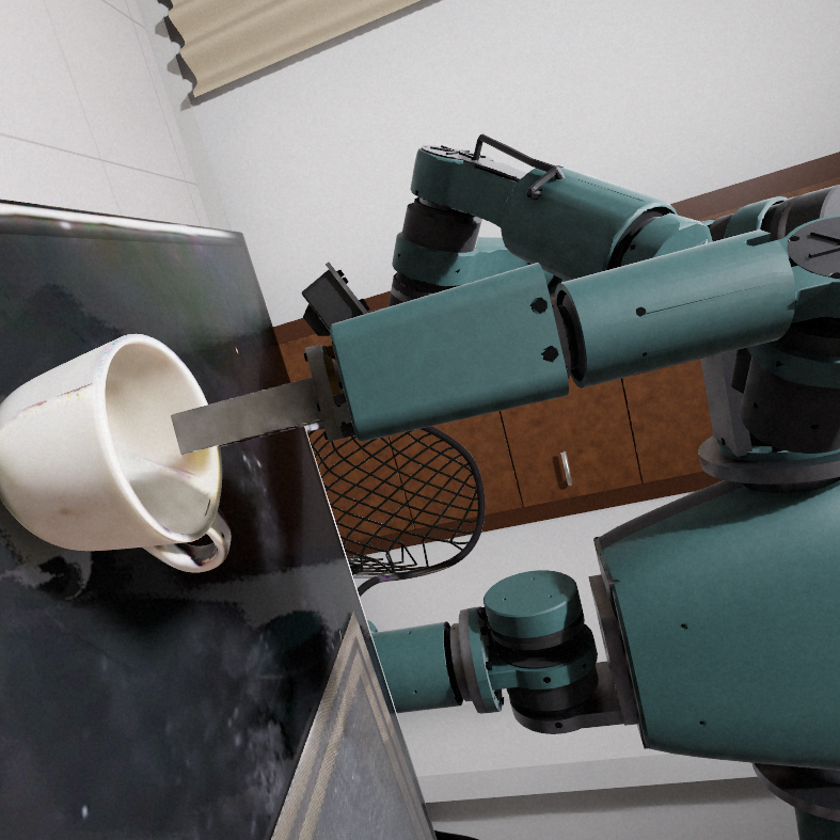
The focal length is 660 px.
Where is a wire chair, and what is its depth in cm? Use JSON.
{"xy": [431, 430], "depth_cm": 165.8}
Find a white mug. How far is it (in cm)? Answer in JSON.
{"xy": [84, 455], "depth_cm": 23.5}
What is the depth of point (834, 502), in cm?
60.6
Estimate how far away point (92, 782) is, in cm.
27.7
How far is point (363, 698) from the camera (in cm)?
60.7
